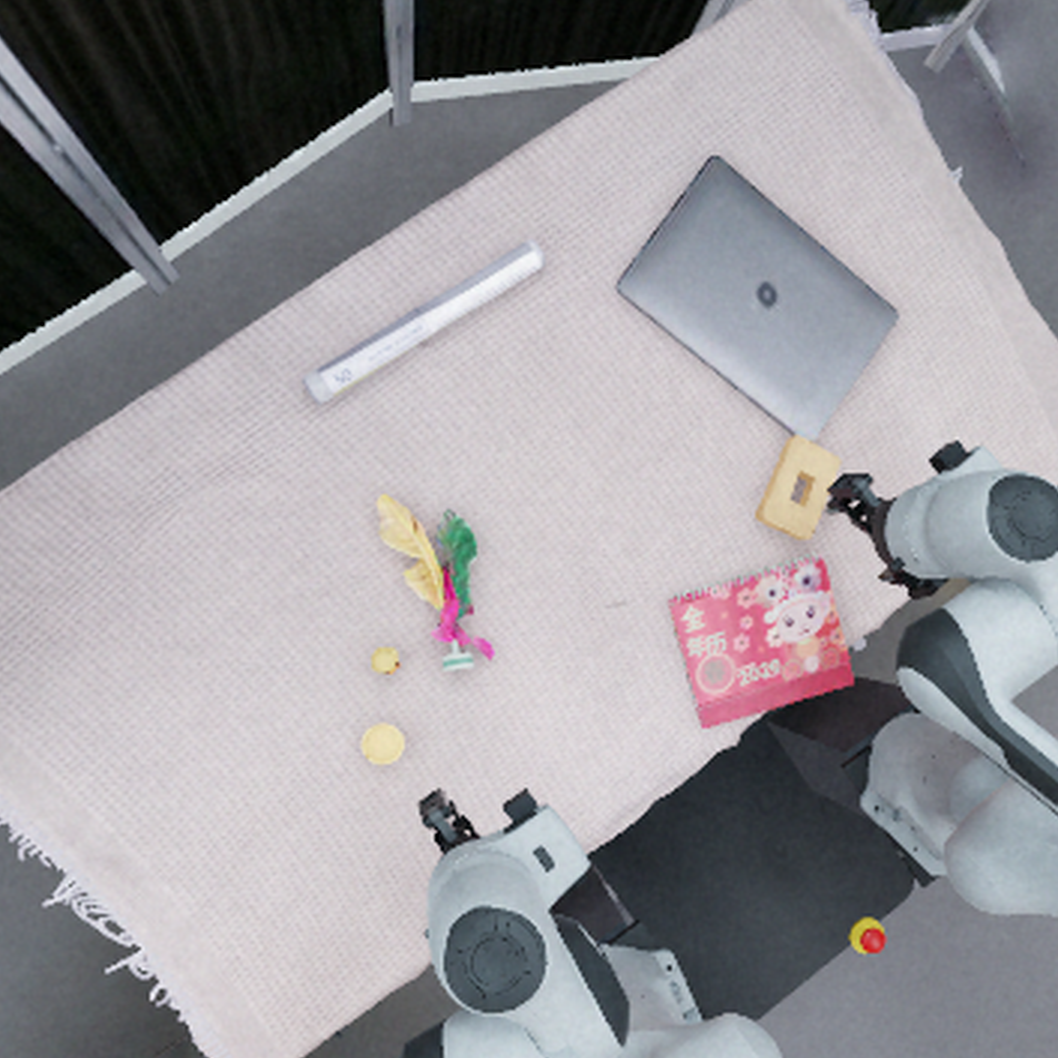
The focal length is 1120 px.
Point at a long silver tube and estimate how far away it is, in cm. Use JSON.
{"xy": [328, 373], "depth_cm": 128.0}
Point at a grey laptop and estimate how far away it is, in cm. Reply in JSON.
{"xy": [699, 289], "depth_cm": 138.8}
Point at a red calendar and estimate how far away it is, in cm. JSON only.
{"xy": [789, 615], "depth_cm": 144.1}
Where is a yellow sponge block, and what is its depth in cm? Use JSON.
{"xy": [783, 517], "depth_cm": 141.3}
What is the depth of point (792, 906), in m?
2.07
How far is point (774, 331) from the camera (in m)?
1.41
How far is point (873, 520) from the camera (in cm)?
109.1
